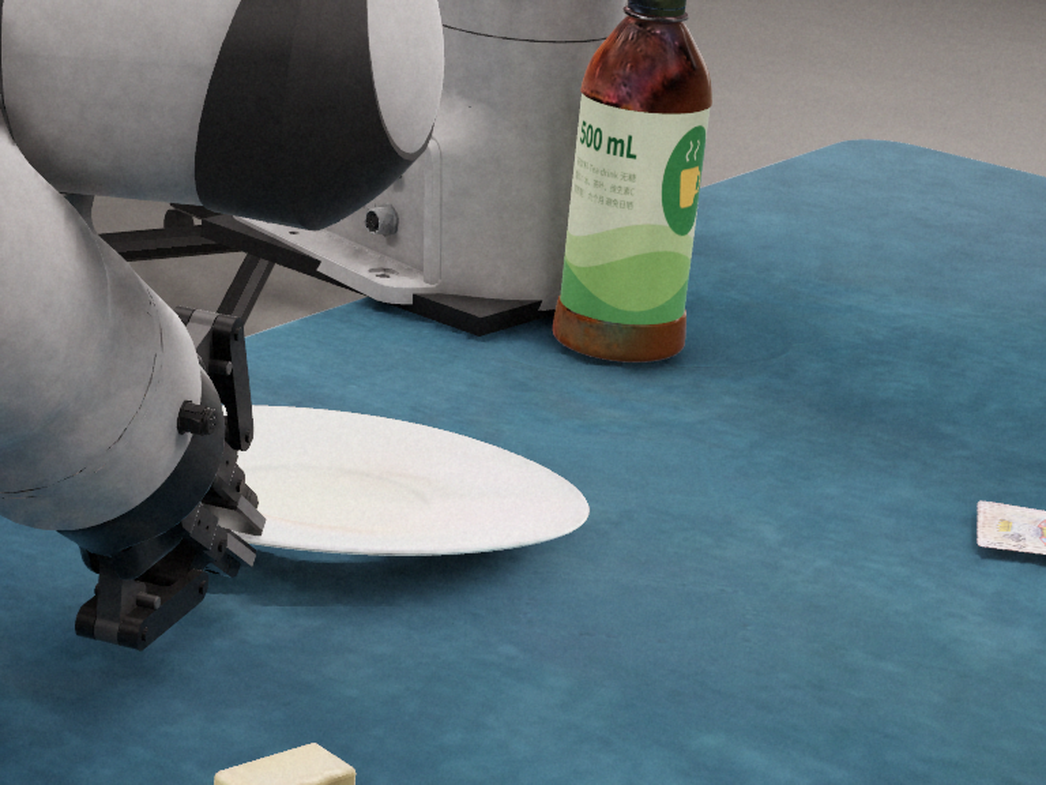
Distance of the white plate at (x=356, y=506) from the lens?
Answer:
1.15 m
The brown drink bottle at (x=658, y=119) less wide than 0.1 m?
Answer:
Yes
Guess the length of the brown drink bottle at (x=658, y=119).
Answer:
0.17 m
